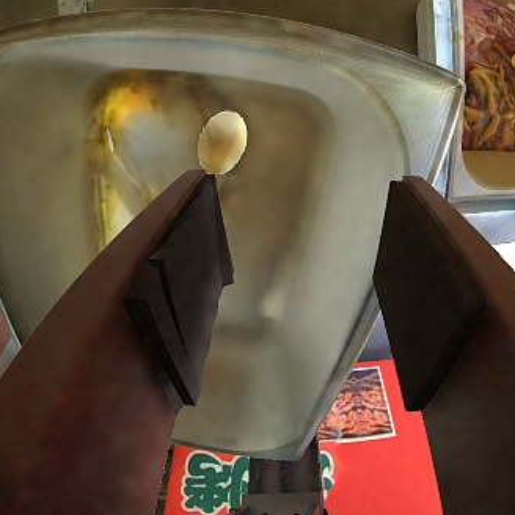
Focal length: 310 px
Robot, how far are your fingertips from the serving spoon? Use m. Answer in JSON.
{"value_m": 0.21}

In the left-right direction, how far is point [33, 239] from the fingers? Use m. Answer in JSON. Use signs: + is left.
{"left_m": 0.21}

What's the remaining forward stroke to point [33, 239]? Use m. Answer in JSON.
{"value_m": 0.09}

